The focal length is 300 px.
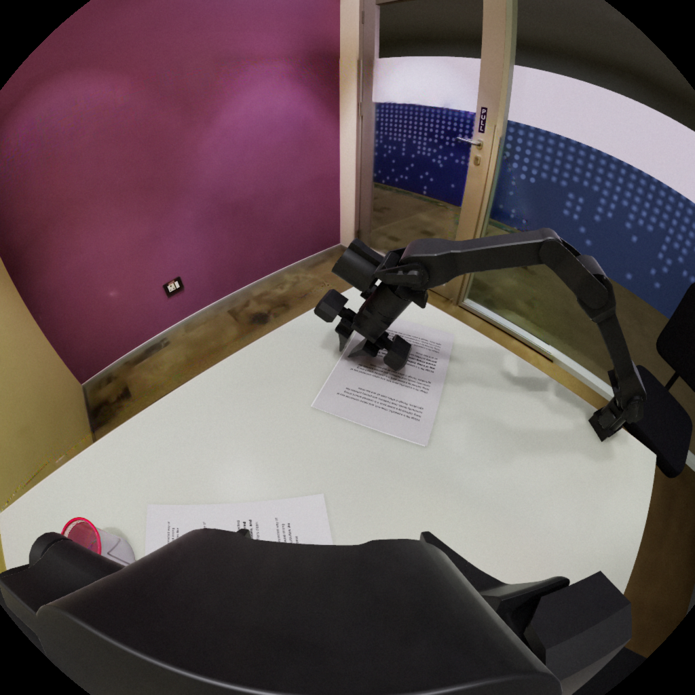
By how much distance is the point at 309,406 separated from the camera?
521 mm

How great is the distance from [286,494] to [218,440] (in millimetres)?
154

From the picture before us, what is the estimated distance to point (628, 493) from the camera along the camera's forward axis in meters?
0.346

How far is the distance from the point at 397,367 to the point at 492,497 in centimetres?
27.8

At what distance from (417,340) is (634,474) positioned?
23.05 inches

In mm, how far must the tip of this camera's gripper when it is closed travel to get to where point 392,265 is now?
370

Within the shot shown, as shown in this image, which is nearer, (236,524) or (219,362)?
(236,524)

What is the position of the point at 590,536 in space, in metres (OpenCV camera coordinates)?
(0.410, 0.319, 0.310)

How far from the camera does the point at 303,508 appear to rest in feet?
1.271

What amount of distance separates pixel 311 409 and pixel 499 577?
417mm

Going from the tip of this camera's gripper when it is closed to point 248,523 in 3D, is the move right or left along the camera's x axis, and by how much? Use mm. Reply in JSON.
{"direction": "left", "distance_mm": 137}

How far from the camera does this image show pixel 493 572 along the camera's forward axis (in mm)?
305

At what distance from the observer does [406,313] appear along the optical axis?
27.93 inches

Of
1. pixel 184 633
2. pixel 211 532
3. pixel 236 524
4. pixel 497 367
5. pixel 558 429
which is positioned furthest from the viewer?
pixel 497 367

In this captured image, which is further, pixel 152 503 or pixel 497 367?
pixel 497 367

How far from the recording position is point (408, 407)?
0.515 m

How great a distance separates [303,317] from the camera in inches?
27.36

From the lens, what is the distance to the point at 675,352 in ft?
2.462

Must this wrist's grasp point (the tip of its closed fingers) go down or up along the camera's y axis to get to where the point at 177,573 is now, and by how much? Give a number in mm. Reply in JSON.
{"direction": "up", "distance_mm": 73}

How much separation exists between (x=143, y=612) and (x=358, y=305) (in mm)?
729

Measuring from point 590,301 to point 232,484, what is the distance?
0.577 meters

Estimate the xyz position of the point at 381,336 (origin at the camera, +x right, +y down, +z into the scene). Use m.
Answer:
(0.061, -0.019, 0.526)

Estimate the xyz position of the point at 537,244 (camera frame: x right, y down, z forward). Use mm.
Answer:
(236, -127, 301)

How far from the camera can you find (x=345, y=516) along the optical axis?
1.251ft

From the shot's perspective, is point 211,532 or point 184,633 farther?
point 211,532

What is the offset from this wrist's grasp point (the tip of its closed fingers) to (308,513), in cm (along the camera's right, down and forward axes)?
(-5.0, 14.2, 25.6)

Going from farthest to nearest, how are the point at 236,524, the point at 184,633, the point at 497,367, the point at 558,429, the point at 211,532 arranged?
the point at 497,367, the point at 558,429, the point at 236,524, the point at 211,532, the point at 184,633
